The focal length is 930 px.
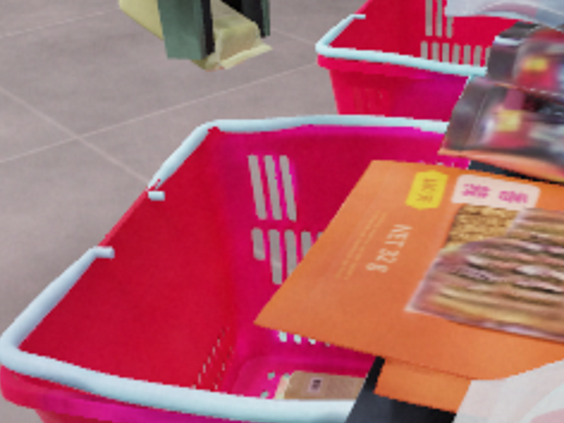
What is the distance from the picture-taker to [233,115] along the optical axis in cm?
157.6

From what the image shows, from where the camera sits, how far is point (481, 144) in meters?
0.380

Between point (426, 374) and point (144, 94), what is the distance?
1.448m

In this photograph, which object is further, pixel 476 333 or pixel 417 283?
pixel 417 283

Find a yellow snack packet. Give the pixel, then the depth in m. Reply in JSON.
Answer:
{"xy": [230, 25], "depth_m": 0.461}

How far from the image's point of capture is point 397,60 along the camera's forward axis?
863 millimetres

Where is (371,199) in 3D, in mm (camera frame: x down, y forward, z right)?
(-5, 370, 35)

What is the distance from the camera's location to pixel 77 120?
1566 millimetres

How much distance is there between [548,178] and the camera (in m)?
0.368

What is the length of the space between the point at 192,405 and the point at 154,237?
24.8 cm

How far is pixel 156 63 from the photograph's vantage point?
5.954 feet

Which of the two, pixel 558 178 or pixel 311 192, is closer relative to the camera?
pixel 558 178

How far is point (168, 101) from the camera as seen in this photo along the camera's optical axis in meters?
1.637

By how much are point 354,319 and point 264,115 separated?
51.10 inches

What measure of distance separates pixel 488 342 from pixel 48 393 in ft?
0.865

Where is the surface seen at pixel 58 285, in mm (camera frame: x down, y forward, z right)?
(44, 539, -131)

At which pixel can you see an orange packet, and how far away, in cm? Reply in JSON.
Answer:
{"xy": [405, 388], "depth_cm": 26.8}

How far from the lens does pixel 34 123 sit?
1.559m

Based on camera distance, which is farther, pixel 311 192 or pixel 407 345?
pixel 311 192
